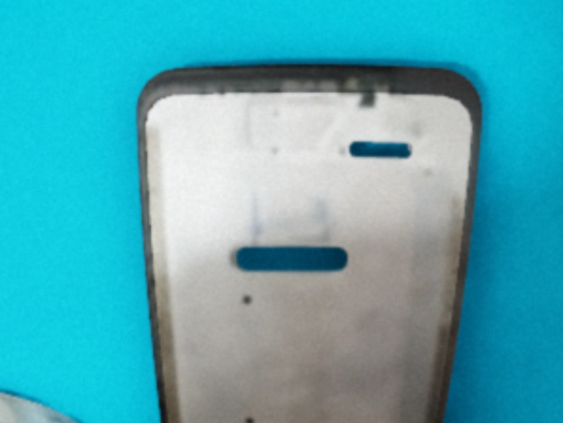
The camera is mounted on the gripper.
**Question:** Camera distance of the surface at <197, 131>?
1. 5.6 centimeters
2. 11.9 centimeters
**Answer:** 2. 11.9 centimeters

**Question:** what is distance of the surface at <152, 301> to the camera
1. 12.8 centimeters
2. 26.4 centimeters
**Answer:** 1. 12.8 centimeters

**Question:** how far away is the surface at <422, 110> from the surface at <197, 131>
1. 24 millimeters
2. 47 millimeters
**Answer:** 2. 47 millimeters

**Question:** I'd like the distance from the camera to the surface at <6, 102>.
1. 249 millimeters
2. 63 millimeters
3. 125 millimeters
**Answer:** 3. 125 millimeters

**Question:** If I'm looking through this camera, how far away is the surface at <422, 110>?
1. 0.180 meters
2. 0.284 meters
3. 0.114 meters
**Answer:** 3. 0.114 meters

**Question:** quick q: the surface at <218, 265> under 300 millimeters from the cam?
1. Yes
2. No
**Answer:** 1. Yes

